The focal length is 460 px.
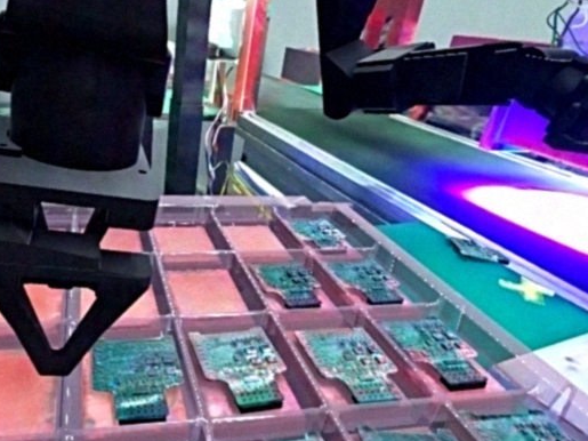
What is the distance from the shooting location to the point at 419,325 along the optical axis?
0.380m

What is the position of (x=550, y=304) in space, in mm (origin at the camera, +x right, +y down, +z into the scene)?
(250, 97, 575)

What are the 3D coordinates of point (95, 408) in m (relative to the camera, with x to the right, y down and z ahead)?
(-0.115, 0.108, 0.232)

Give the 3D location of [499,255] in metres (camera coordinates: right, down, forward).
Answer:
(0.235, 0.053, 0.675)

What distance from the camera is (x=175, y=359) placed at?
277 millimetres

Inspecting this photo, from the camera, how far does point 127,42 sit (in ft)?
0.503

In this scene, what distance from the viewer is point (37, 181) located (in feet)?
0.486

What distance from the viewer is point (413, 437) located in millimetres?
271

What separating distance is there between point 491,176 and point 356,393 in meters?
0.875

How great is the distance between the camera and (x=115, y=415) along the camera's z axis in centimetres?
22.5

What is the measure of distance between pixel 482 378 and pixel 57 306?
0.294 m

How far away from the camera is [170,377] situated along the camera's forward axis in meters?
0.262

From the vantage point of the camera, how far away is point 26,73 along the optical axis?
156 millimetres

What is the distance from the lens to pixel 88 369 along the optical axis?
0.257m
